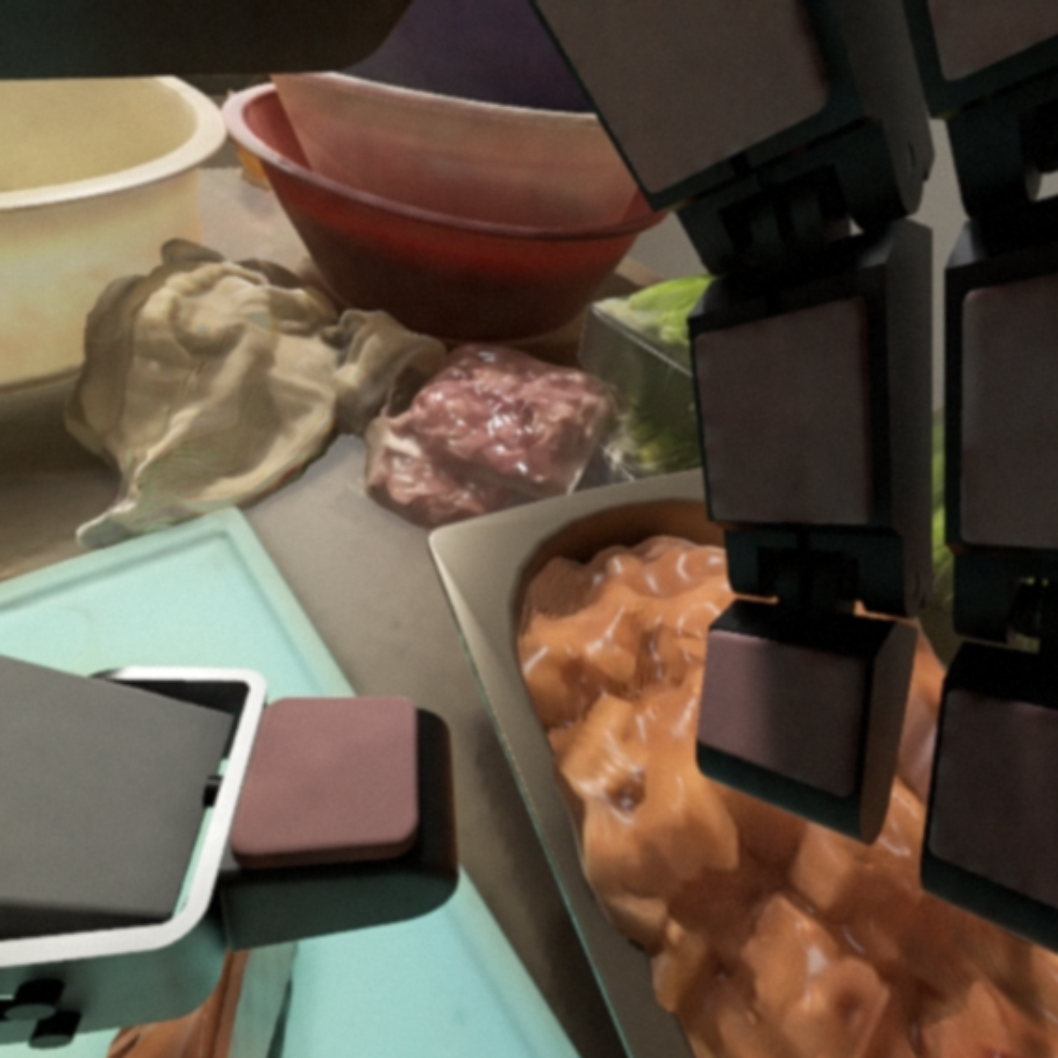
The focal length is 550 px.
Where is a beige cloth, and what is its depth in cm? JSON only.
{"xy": [212, 425], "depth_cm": 27.1}
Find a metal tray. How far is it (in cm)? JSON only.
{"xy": [473, 574], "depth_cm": 20.5}
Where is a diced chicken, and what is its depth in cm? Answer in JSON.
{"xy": [771, 986], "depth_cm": 12.5}
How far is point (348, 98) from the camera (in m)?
0.303
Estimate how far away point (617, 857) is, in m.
0.140
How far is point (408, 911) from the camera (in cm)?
7.1
